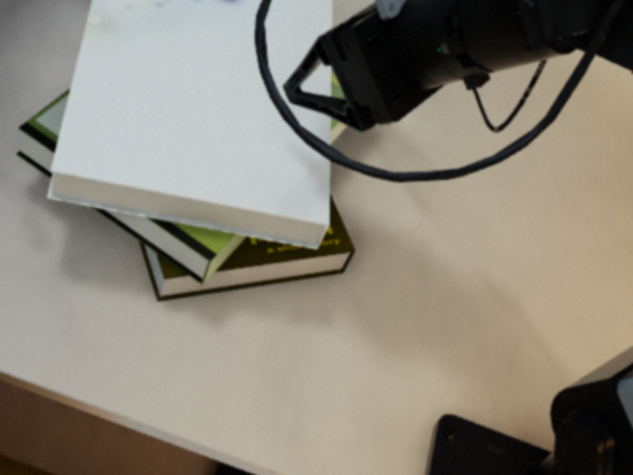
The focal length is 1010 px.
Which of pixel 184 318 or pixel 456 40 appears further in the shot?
pixel 184 318

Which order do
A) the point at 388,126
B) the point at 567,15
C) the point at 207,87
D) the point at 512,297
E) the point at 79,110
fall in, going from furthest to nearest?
1. the point at 388,126
2. the point at 512,297
3. the point at 207,87
4. the point at 79,110
5. the point at 567,15

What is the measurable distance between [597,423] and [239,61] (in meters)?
0.37

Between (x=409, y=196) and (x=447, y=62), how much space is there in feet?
0.89

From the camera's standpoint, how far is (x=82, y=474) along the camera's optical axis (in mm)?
1415

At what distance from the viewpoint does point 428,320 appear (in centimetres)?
79.3

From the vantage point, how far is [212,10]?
79.5 centimetres

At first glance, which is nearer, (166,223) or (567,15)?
(567,15)

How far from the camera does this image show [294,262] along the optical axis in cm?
75.7

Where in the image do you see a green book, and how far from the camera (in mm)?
(213, 246), 698 mm

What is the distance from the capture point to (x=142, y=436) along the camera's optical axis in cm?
147.3

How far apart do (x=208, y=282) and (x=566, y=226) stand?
1.121 feet

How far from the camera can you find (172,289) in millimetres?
728

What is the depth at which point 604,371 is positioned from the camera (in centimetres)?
61.4

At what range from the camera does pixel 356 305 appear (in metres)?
0.78

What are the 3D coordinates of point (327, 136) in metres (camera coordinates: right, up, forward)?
(0.008, 0.075, 0.749)

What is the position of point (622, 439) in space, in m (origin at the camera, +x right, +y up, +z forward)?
(0.177, -0.117, 0.594)
